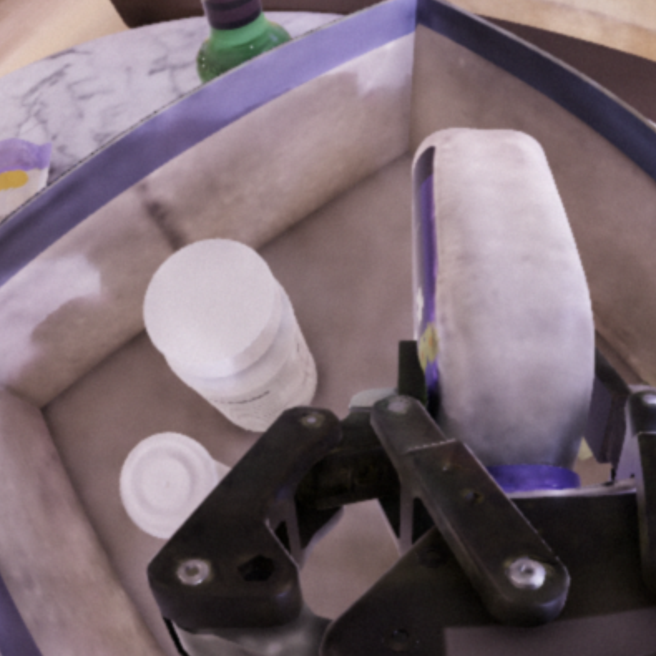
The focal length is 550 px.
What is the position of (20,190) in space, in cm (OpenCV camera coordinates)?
(-20.3, -8.5, 31.4)

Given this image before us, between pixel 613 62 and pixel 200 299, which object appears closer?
pixel 200 299

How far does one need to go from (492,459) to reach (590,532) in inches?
1.66

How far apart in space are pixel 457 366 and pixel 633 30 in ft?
1.05

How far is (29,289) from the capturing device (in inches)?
8.37

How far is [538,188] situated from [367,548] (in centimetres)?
17.0

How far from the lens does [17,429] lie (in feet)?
0.78

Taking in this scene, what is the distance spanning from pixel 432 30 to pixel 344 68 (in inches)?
1.77

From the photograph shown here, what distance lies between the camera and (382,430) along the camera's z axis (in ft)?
0.37

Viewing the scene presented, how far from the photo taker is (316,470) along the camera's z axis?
0.379 ft

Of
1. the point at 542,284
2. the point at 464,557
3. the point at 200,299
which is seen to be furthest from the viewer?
the point at 200,299

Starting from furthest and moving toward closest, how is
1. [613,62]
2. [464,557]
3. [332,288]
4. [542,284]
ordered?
[613,62] > [332,288] > [542,284] > [464,557]

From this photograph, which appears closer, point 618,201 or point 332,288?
point 618,201

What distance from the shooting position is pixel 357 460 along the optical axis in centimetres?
11.7

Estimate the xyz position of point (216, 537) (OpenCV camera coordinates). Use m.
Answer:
(-0.019, 0.034, 0.084)

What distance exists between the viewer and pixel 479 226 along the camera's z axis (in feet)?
0.47

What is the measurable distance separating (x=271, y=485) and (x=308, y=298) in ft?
0.63

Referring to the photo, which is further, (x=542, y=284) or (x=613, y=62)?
(x=613, y=62)

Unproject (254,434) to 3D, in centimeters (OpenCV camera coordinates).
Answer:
(-3.6, 5.1, 26.0)

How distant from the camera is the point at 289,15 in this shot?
1.264 feet

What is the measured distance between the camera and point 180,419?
0.875 ft

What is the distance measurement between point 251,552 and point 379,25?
0.22m

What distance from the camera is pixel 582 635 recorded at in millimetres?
62
